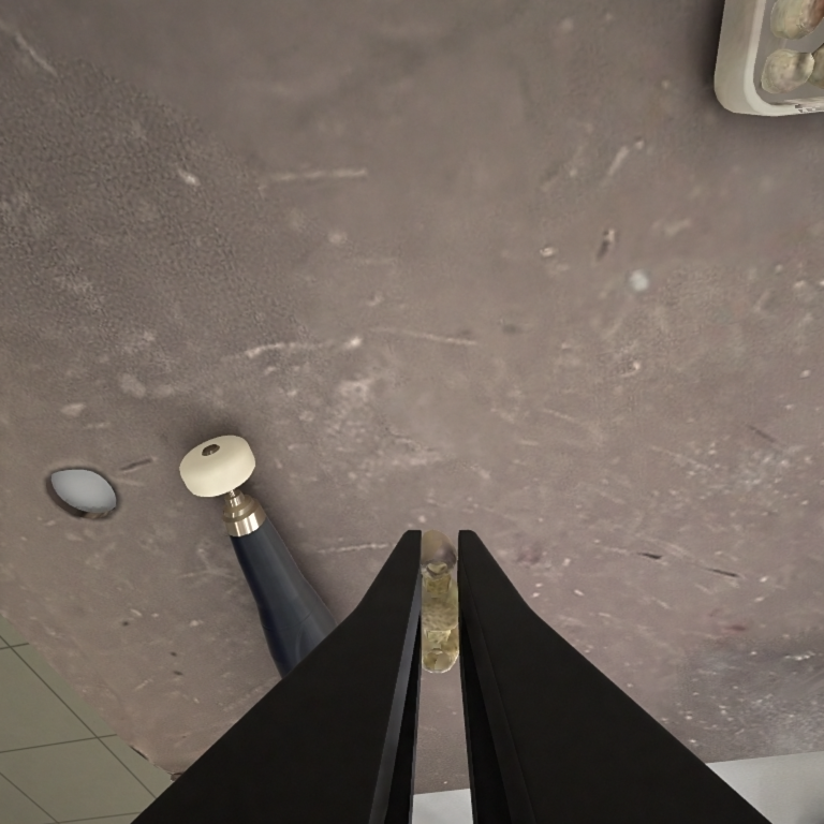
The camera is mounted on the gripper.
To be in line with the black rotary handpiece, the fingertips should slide 0.055 m to the left.
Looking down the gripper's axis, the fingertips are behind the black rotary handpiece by 0.045 m.
